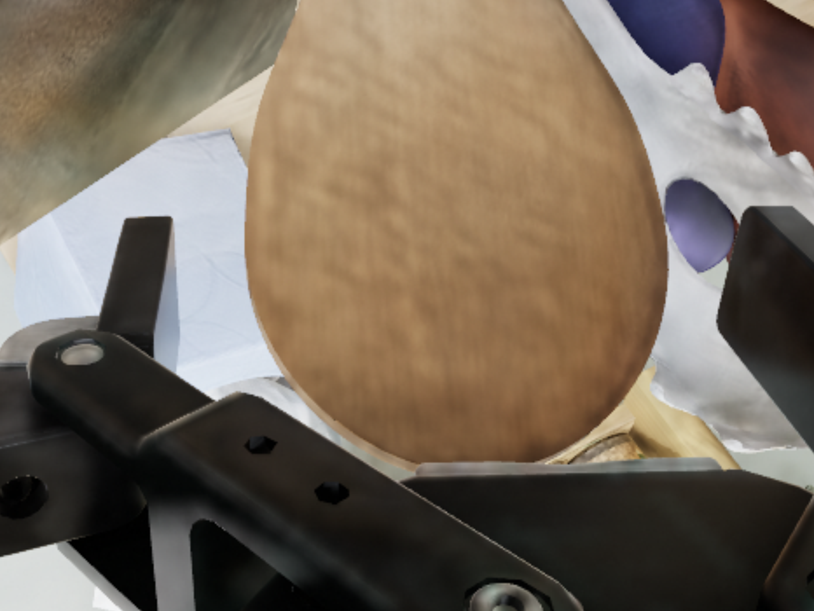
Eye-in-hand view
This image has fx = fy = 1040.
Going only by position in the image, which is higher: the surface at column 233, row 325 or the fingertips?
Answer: the fingertips
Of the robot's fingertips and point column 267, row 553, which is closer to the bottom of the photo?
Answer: point column 267, row 553
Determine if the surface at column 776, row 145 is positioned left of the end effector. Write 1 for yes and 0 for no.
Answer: 0
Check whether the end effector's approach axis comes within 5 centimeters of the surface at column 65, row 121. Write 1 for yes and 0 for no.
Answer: 0
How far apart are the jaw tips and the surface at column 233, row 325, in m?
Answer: 0.290 meters
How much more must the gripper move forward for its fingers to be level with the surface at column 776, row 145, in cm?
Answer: 8.7 centimeters
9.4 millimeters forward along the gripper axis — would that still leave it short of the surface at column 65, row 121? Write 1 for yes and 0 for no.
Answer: 1
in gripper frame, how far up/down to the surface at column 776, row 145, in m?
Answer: down: 0.018 meters
